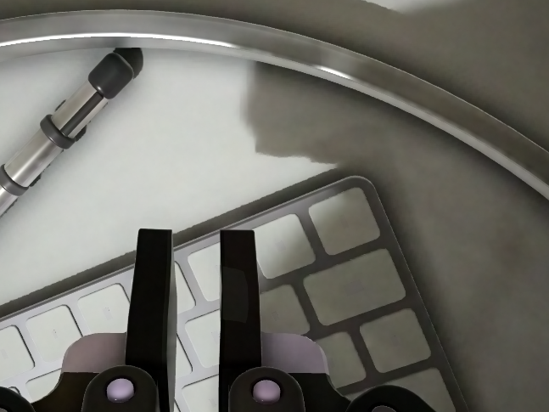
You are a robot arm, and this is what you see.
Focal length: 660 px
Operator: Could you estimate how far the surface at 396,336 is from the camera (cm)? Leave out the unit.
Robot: 18.9
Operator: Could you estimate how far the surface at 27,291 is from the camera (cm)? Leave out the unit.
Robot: 20.9
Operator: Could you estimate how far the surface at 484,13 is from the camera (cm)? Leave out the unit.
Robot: 18.4
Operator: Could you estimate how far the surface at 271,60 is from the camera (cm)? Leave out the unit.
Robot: 18.0
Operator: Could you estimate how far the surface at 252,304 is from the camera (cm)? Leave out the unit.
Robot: 12.5
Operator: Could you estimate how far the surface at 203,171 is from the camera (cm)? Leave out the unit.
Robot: 19.8
